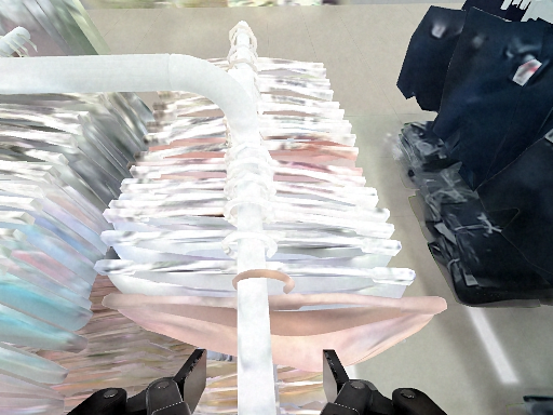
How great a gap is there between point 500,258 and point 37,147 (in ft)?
5.889

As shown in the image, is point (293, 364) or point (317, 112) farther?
point (317, 112)

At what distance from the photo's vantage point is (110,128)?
45.7 centimetres

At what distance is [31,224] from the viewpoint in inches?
10.98

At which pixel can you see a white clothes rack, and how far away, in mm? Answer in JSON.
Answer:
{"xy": [109, 75], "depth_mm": 184}

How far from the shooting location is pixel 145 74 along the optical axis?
0.601 feet

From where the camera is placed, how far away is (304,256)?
11.42 inches

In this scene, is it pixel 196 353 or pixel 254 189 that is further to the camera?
pixel 254 189

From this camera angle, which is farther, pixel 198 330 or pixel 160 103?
pixel 160 103

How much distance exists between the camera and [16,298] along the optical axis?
278 millimetres

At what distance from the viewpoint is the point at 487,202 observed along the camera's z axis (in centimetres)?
116.4

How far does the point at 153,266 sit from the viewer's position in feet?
0.735

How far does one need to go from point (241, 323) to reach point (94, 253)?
0.313m

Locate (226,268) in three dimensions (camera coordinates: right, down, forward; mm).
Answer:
(-43, 52, 218)

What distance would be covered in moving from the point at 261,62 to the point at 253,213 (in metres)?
0.371

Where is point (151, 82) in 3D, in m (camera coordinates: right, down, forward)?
(-0.092, -0.092, 0.187)

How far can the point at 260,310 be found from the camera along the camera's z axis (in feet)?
0.494

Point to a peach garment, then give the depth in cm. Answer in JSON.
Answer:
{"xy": [406, 317], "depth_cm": 21.4}

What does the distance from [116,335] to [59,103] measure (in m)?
0.459
